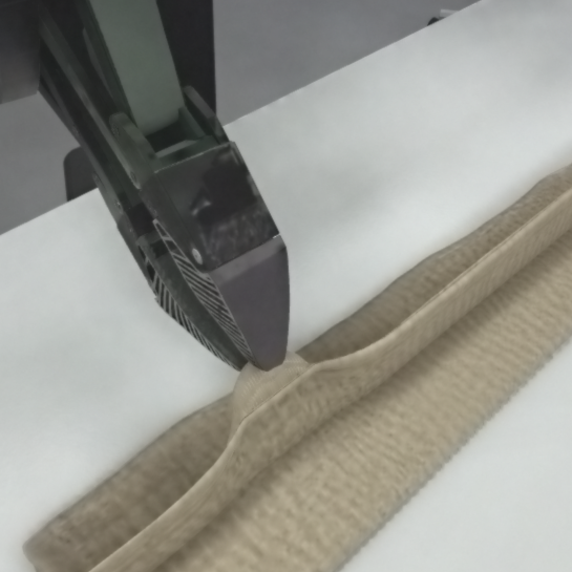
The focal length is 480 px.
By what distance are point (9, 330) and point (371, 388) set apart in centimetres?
18.6

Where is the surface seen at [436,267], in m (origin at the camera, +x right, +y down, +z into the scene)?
(0.087, -0.007, 0.291)

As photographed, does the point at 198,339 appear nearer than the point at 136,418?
Yes

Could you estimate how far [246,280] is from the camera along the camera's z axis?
14.7 centimetres

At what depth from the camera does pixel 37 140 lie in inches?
61.57

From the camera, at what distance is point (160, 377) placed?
23.1cm

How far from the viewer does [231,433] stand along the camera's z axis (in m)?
0.174

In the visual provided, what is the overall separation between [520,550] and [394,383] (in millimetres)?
89

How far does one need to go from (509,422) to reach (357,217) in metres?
0.153

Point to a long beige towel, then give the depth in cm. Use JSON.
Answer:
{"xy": [289, 448], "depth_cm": 20.1}

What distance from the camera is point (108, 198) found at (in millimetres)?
185

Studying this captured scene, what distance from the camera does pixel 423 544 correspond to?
0.627ft

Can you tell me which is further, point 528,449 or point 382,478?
point 528,449

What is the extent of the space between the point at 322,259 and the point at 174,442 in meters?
0.141

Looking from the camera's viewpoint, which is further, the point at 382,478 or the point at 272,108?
the point at 272,108

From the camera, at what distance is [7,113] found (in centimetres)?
163.1

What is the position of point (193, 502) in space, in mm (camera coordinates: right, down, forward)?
(-33, 78, 160)

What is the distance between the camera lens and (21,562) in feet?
0.561
